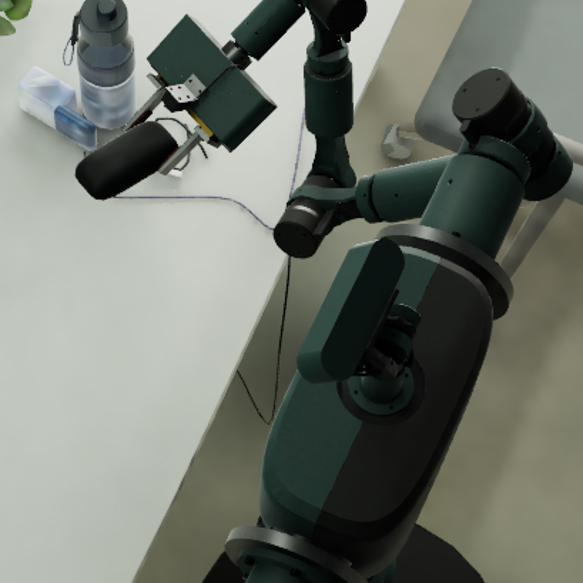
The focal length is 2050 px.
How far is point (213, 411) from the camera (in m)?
2.688
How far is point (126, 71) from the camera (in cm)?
270.0
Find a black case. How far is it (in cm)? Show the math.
Location: (94, 173)
Edge pixels: (82, 186), (170, 134)
Size in the image = sqrt((170 - 82)^2 + (186 - 134)^2) = 102 px
Physical size ≈ 12.8 cm
Depth = focal length * physical size / size in the image = 2050 * 12.8 / 102 = 257.3 cm
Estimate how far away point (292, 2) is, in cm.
240.6
